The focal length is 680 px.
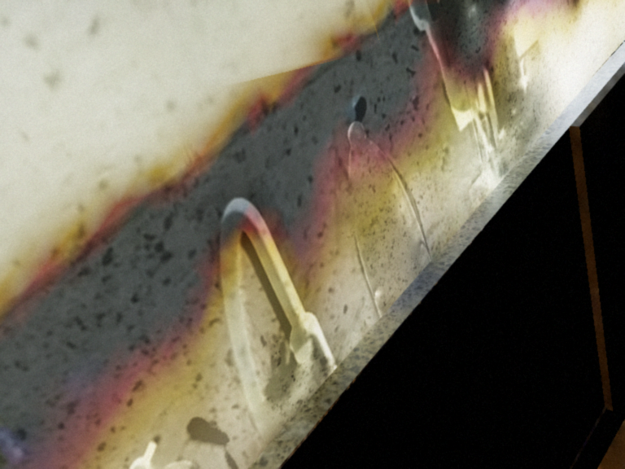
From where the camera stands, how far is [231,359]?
69.5 cm

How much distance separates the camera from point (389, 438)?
2.985 ft

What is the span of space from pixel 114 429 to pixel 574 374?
1023 mm

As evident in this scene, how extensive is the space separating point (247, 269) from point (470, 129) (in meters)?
0.42

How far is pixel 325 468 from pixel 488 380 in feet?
1.24

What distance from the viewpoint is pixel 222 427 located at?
703 millimetres

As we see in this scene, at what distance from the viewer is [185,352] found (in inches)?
25.62

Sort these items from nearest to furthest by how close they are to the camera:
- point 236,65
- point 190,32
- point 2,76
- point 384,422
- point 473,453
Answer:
point 2,76 < point 190,32 < point 236,65 < point 384,422 < point 473,453

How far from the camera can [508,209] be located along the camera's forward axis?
103.1 centimetres

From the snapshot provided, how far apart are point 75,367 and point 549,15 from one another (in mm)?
853

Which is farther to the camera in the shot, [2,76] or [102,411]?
[102,411]

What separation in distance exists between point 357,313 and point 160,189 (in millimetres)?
329

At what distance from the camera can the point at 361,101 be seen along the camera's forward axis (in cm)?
76.5

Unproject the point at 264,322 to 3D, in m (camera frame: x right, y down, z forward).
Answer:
(-0.050, 0.093, 0.719)

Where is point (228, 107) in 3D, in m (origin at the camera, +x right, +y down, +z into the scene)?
(-0.078, -0.119, 0.633)

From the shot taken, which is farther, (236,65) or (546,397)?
(546,397)

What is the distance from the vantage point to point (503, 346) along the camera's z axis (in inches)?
43.39

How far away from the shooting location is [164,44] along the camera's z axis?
1.882ft

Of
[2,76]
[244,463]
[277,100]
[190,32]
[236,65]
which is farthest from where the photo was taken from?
[244,463]

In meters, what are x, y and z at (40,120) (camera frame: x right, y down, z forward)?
(-0.204, -0.086, 0.510)

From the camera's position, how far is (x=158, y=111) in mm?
581

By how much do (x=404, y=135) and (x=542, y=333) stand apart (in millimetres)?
557

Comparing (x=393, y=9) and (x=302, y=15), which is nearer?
(x=302, y=15)
